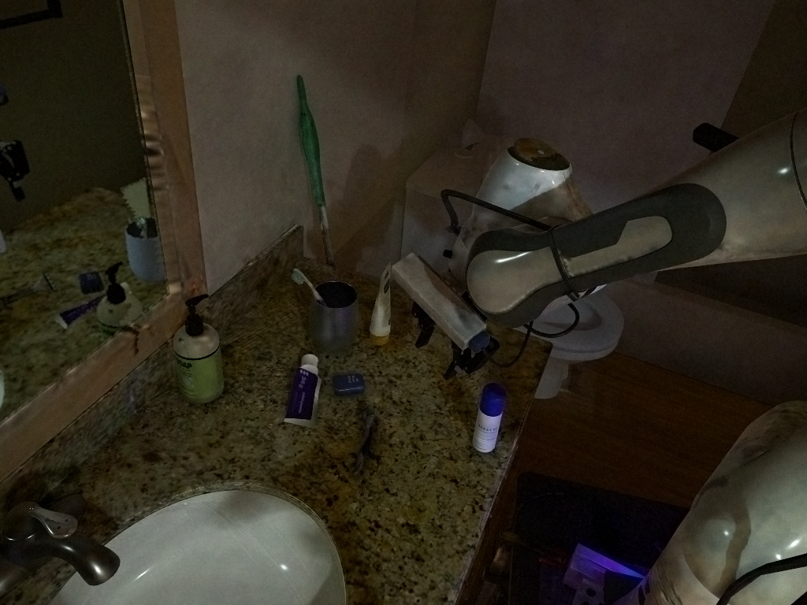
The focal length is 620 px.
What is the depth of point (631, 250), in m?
0.51
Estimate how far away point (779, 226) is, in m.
0.47
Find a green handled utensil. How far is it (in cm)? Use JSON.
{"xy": [312, 141], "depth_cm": 116.8}
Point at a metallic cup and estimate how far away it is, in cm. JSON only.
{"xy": [340, 331], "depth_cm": 106.6}
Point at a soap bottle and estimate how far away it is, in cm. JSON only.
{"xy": [195, 374], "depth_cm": 94.6}
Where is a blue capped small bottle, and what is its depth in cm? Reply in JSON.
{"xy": [485, 438], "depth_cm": 95.1}
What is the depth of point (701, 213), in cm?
47.6
